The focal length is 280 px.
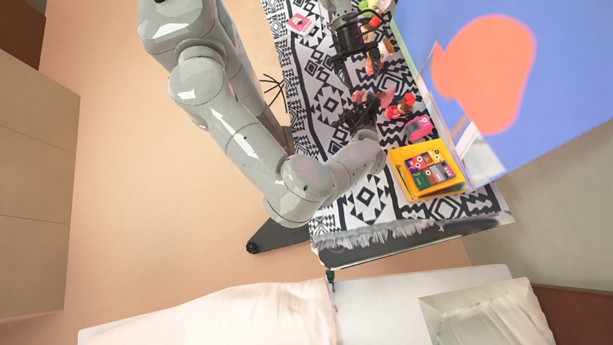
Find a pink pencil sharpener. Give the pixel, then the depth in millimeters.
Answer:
(418, 125), 955 millimeters

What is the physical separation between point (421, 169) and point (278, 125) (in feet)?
1.943

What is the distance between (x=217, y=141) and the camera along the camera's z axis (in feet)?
1.743

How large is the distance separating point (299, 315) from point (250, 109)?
0.838 meters

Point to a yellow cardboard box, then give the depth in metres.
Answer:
[406,152], 0.936 metres

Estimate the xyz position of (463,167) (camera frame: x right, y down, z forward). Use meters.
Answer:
(0.502, -0.016, 0.895)

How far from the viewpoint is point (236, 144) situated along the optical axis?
502 millimetres

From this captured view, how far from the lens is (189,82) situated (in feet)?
1.733

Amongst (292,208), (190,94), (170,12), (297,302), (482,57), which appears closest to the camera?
(292,208)

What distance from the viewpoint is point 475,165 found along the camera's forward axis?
84.0cm

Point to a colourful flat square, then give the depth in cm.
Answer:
[435,171], 87.8 cm

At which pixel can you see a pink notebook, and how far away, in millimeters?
(300,26), 1270 millimeters

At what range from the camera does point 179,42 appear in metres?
0.577

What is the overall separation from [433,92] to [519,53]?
342 millimetres

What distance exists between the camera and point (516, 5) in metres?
0.616

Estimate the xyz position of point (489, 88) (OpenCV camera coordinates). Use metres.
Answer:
(0.480, -0.218, 0.732)

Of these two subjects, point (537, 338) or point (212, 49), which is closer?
point (212, 49)

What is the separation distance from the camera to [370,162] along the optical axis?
0.655 m

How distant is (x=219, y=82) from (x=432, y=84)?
2.475 feet

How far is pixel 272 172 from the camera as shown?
0.479 meters

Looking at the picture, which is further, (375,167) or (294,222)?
(375,167)

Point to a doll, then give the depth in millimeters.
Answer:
[406,105], 970 millimeters
